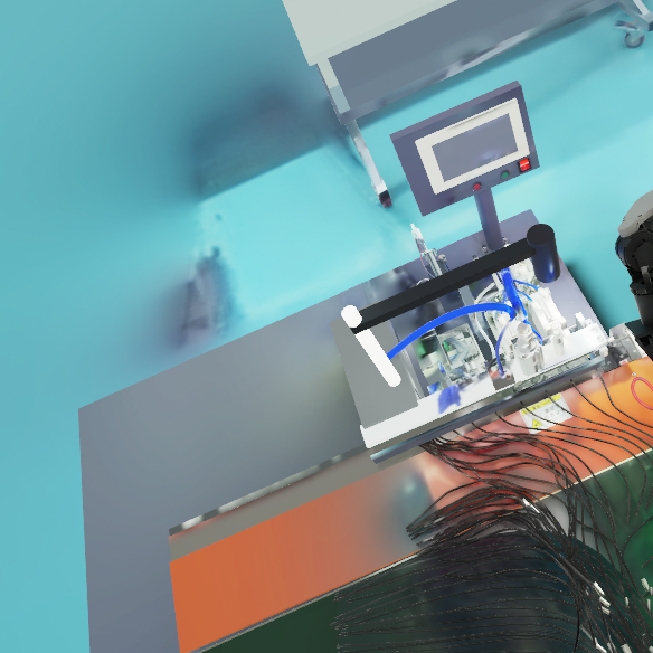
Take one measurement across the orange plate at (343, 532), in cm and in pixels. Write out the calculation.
Actual size: about 56.8 cm
Edge pixels: (175, 609), (472, 479)
Size in pixels = sqrt((472 - 175)^2 + (609 - 479)^2) = 324 px
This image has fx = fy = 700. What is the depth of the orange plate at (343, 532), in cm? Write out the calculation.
Distance = focal length * actual size / size in pixels = 700 * 56.8 / 324 = 122.7 cm
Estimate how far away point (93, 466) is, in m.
1.579
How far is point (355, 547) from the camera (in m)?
1.206
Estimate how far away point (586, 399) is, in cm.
123.6
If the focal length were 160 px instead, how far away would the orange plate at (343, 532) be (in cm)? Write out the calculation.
Distance = focal length * actual size / size in pixels = 160 * 56.8 / 324 = 28.0 cm
